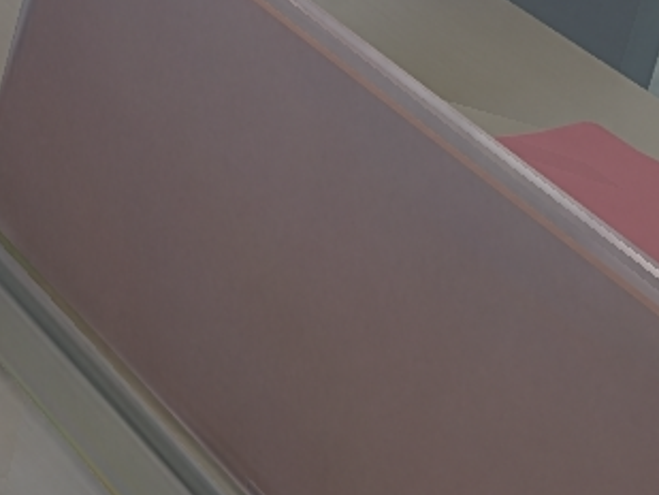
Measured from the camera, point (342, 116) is 85 cm away.
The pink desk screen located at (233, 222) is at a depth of 91 cm.
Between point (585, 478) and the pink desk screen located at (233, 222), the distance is 19 cm.
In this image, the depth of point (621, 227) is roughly 119 cm.
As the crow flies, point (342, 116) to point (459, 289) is 8 cm.
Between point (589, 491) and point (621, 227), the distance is 42 cm.
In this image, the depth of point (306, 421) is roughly 89 cm.
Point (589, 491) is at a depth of 78 cm.
